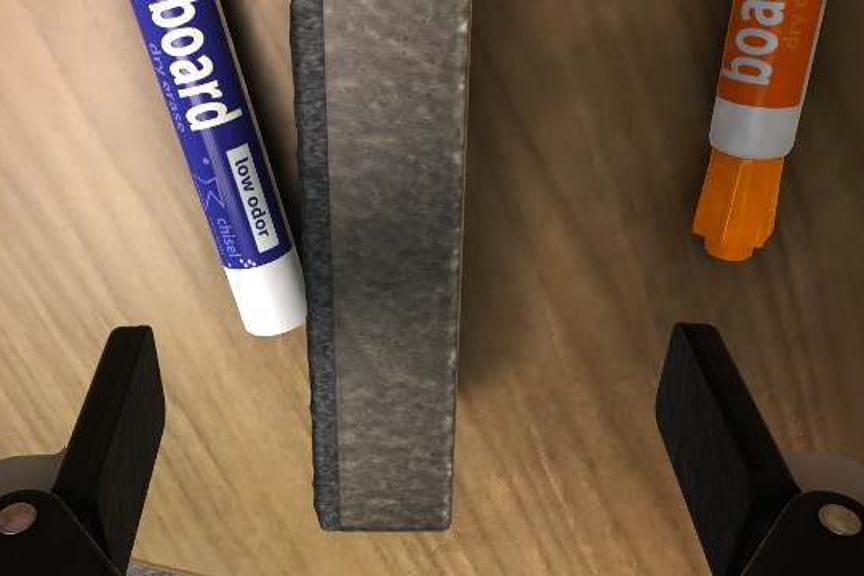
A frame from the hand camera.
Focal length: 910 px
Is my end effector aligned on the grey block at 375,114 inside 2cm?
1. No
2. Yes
1

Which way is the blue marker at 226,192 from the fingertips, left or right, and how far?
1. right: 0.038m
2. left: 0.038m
2

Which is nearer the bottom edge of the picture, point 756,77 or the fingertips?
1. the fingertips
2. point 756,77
1

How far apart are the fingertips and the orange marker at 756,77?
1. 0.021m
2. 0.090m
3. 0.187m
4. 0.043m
2

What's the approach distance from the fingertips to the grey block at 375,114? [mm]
12mm

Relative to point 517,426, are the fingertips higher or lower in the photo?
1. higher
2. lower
1

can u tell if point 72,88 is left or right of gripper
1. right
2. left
2

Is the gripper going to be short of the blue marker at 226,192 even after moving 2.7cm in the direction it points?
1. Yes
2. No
1

